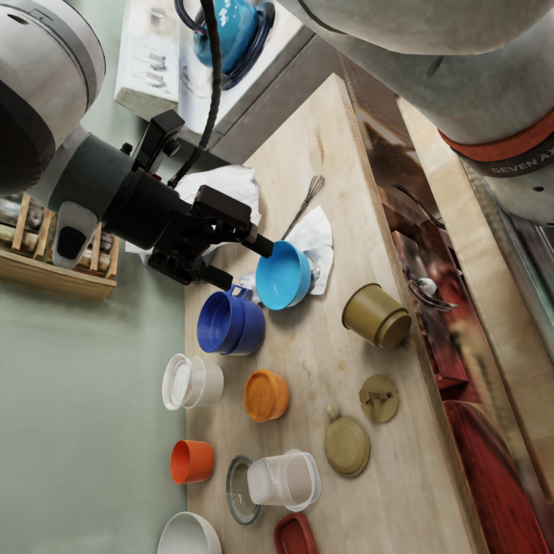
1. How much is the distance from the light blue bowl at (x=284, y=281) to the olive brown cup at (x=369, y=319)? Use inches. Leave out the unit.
9.6
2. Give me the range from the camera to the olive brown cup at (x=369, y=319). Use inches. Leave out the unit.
18.9
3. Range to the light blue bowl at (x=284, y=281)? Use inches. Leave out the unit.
27.5
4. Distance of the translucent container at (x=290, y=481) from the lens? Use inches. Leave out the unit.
20.6
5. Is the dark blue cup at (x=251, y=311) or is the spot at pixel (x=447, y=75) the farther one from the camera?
dark blue cup at (x=251, y=311)
